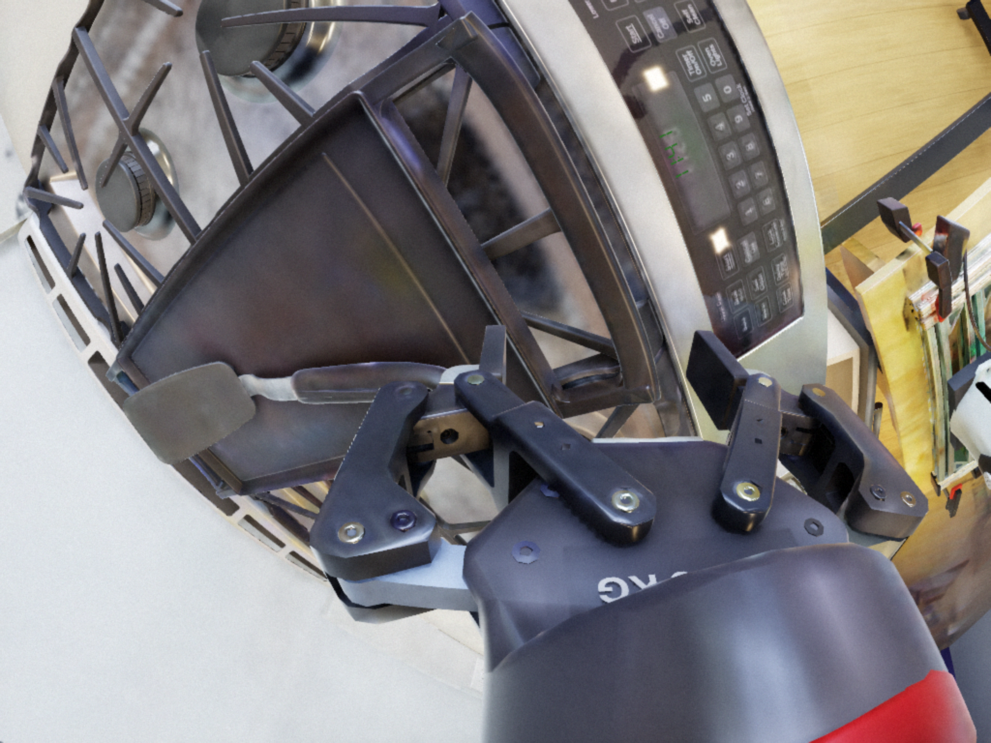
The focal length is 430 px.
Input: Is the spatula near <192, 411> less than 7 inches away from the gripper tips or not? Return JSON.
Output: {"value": false}
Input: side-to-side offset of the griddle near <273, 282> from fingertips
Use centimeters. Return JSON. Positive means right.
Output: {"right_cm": -18.7}
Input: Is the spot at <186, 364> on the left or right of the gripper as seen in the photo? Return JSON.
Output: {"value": "left"}
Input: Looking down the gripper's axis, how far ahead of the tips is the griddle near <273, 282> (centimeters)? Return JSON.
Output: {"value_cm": 8.2}
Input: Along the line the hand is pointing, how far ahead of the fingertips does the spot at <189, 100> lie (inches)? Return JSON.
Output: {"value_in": 7.0}
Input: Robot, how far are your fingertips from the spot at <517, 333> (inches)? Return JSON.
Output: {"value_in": 2.8}
